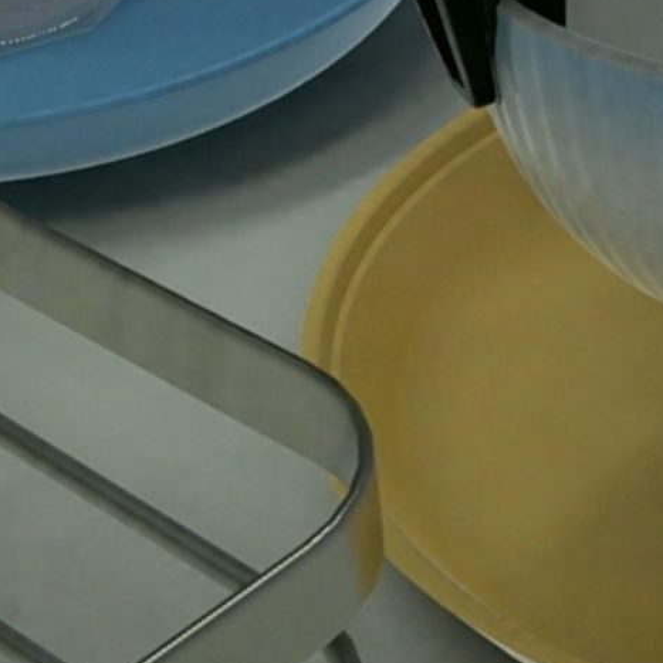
> If I'm looking through this camera, how far away is pixel (402, 90)? [m] Tell me briefly.
About 0.58 meters.
> Give the depth of pixel (97, 491) relative to the camera. [m] Tell me briefly.
About 0.36 meters from the camera.
> How far does pixel (470, 220) lie from the point of view of this shot? [m] Tell me briefly.
Roughly 0.51 meters from the viewpoint.
> Quick one: depth of pixel (146, 63)? [m] Tell me briefly.
Maybe 0.59 meters.
> If you stretched a string from pixel (146, 63) straight to pixel (514, 43), how long would it be? [m] Tell me briefly.
It comes to 0.21 meters.
> Work out how far pixel (46, 450) is from the camera's viewpoint. [m] Tell me briefly.
About 0.37 meters from the camera.
> Looking at this photo, what's the depth of pixel (514, 43)? [m] Tell me briefly.
Looks like 0.39 meters.
